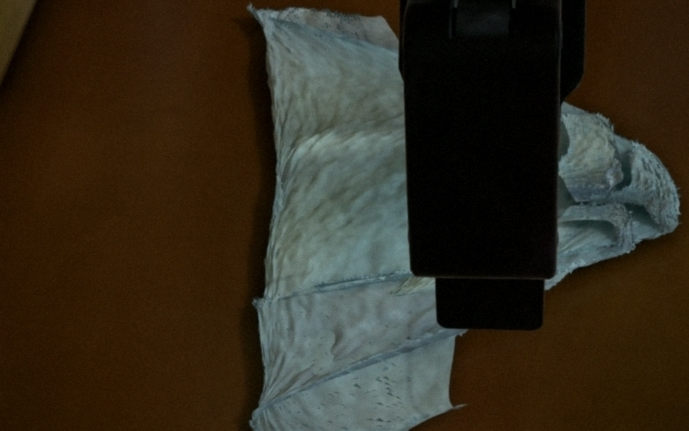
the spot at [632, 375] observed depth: 677 millimetres
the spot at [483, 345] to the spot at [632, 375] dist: 42 millimetres
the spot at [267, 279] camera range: 703 millimetres
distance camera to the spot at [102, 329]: 702 millimetres
